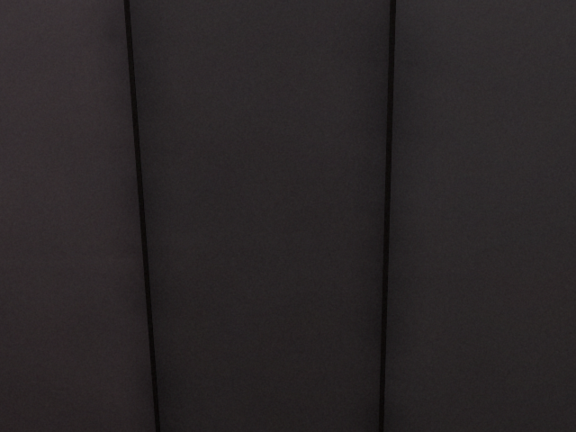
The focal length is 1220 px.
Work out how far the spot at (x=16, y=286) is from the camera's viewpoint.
2.12 m
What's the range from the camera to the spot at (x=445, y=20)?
1.71 m
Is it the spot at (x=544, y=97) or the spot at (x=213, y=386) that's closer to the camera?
the spot at (x=544, y=97)
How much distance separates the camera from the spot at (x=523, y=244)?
1.82 m
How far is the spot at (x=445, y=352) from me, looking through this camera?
1.95 m
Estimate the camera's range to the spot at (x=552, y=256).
1.82 m
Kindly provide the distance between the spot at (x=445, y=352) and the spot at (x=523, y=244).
0.24 m
